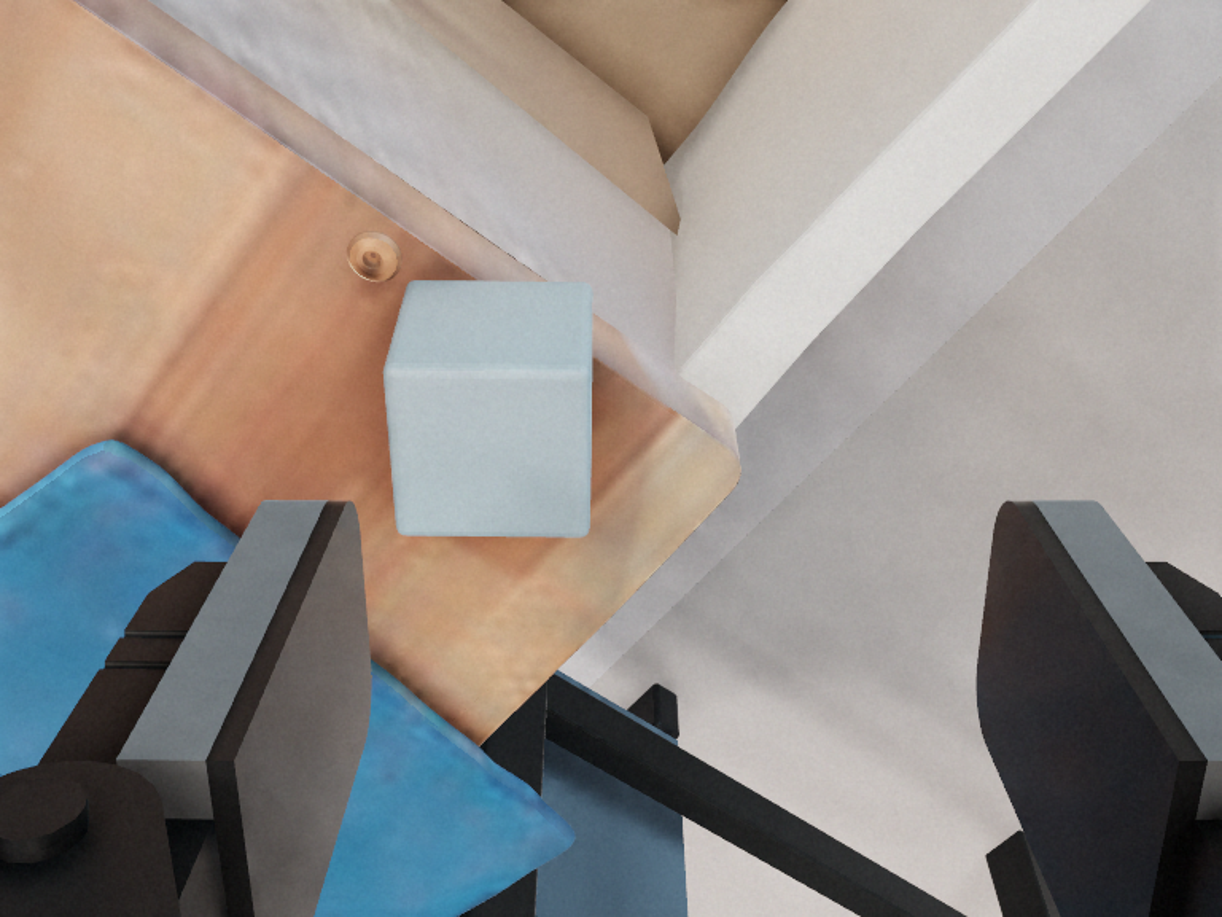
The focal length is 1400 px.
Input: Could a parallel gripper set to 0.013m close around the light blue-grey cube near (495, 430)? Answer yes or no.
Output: no
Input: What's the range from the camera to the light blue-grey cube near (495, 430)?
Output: 0.16m
